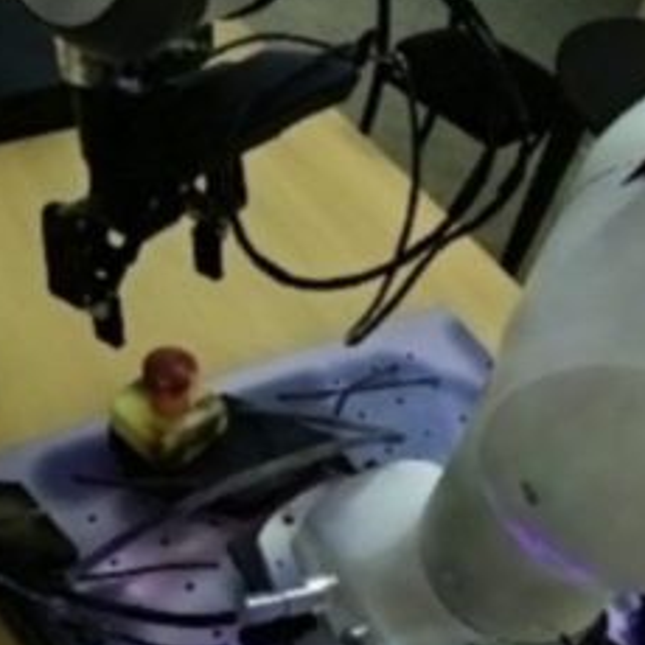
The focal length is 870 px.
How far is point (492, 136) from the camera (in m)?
0.334
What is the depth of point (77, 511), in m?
0.606
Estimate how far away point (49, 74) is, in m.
0.919
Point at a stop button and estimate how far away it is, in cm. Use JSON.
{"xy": [138, 424], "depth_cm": 61.1}
